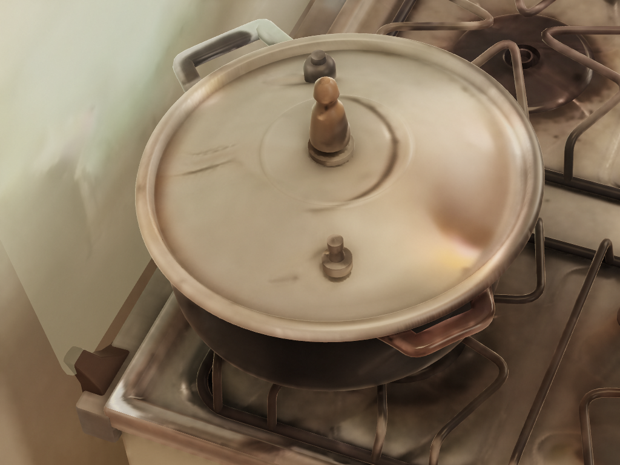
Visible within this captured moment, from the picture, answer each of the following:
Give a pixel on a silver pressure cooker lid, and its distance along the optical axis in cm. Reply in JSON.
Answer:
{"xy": [237, 246], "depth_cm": 101.4}

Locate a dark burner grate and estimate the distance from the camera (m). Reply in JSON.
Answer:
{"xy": [206, 396], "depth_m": 1.115}

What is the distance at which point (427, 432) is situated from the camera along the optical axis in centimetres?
109.4

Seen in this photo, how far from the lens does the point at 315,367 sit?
102.4cm

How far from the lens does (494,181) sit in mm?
1037

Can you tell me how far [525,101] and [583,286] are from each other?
0.562 feet

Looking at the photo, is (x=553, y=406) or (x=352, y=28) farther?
(x=352, y=28)

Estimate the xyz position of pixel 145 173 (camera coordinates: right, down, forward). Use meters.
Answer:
(-0.101, -0.036, 1.060)

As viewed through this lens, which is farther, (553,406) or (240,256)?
(553,406)

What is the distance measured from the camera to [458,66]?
110.2 centimetres

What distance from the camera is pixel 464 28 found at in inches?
50.36

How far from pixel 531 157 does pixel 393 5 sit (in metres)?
0.35

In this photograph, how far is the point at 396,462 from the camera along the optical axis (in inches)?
42.21

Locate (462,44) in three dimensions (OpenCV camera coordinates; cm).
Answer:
(11.6, -14.3, 131.8)

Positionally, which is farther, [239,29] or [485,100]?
[239,29]

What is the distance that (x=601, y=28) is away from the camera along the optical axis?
1264 millimetres

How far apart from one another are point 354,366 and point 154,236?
0.464 feet

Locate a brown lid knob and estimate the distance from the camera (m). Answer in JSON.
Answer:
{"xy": [333, 132], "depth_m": 1.007}

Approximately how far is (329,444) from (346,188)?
0.571 ft

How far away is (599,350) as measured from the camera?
1127mm
